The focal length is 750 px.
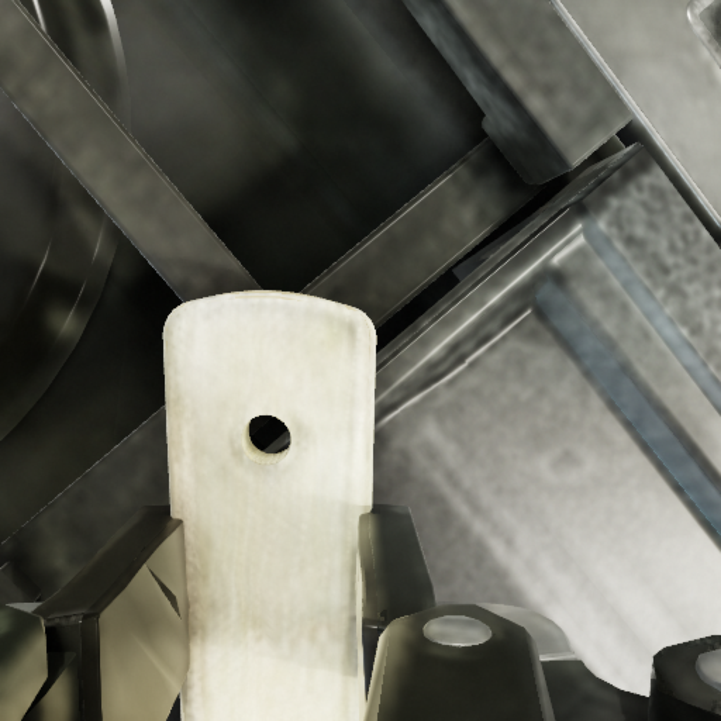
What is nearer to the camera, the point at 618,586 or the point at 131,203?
the point at 131,203

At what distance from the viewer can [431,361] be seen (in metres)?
0.119

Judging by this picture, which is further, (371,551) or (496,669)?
(371,551)

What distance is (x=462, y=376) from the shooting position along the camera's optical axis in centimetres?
12.6

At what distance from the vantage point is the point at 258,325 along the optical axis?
0.092 m

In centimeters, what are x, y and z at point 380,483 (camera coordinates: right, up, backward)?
(0.3, -2.0, -12.1)

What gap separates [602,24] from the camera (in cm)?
13.9

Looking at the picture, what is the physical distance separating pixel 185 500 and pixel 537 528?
0.205ft

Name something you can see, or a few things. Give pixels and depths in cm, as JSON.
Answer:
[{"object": "black stovetop", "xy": [492, 59], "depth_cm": 11.4}]

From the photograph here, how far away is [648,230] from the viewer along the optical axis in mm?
122

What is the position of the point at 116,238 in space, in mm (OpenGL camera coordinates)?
(-52, 26, -159)

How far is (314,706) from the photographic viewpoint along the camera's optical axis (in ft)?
0.318

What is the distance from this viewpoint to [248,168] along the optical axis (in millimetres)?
162

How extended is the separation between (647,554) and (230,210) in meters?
0.107

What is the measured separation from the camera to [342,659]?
96 mm

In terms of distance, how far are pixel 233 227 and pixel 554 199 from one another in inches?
2.67

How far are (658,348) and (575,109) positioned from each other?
0.042m

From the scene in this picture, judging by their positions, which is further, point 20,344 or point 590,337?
point 20,344
